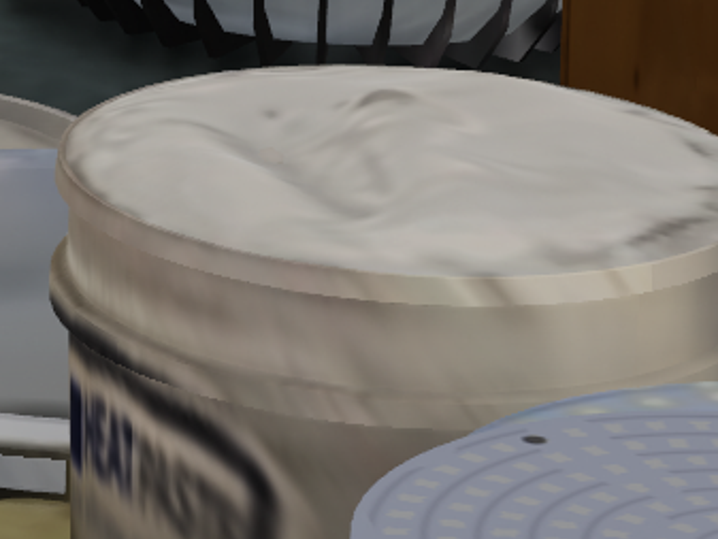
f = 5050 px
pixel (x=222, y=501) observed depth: 74.8 cm
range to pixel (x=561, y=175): 76.2 cm
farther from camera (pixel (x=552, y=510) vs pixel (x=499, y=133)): Pixel (x=499, y=133)
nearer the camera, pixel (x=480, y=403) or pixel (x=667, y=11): Pixel (x=480, y=403)
